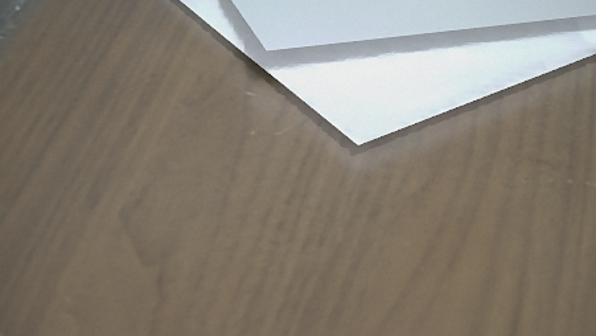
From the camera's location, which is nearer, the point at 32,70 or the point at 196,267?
the point at 196,267

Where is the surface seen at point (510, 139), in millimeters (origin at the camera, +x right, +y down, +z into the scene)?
(72, -10, 557)

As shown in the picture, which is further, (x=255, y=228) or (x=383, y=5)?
(x=383, y=5)

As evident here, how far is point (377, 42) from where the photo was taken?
58.9 cm

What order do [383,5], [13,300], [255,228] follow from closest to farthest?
[13,300] → [255,228] → [383,5]

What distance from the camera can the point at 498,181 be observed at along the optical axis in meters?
0.537

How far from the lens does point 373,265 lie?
498mm

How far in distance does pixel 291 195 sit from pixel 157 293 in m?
0.063

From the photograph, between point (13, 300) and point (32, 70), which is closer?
point (13, 300)

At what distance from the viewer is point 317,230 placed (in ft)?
1.669

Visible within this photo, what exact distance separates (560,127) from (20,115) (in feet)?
0.598

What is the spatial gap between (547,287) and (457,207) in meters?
0.043

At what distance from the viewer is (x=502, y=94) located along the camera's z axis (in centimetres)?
57.8

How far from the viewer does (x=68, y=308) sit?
1.543 feet

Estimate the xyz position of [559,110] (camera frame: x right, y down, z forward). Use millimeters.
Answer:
(91, -20, 574)

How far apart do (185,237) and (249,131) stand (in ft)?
0.194

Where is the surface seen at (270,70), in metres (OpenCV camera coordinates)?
(-0.010, -0.033, 0.568)

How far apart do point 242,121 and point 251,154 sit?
0.018 m

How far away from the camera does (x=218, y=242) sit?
50.0 centimetres

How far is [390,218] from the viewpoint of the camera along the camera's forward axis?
1.695 ft

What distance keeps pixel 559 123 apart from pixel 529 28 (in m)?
0.053

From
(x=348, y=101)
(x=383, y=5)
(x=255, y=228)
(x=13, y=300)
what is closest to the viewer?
(x=13, y=300)

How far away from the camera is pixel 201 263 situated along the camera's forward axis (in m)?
0.491
